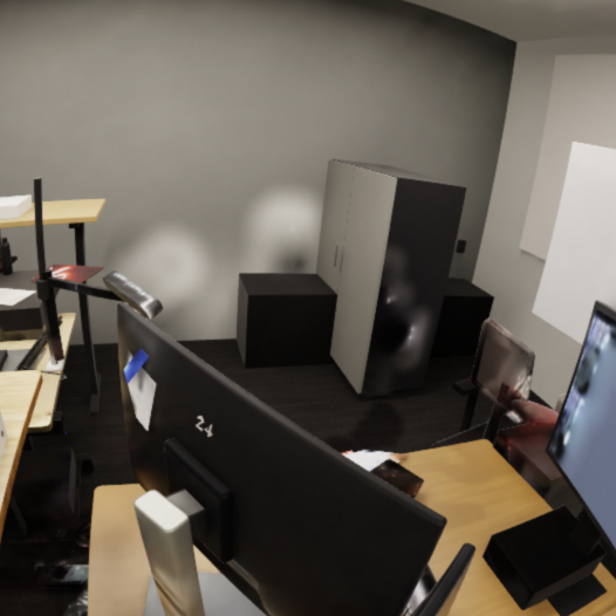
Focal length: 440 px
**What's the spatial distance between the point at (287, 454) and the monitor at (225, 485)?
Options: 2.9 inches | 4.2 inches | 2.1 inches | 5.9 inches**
4.2 inches

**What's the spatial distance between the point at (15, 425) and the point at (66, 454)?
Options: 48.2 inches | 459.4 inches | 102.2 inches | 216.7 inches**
48.2 inches

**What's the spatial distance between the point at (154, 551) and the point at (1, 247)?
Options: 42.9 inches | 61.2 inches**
61.2 inches

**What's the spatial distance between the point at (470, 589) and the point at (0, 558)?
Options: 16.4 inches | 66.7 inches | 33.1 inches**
66.7 inches

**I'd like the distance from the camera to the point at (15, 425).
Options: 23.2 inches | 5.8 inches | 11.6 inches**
23.2 inches

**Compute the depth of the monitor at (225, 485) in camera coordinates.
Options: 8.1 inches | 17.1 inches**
17.1 inches

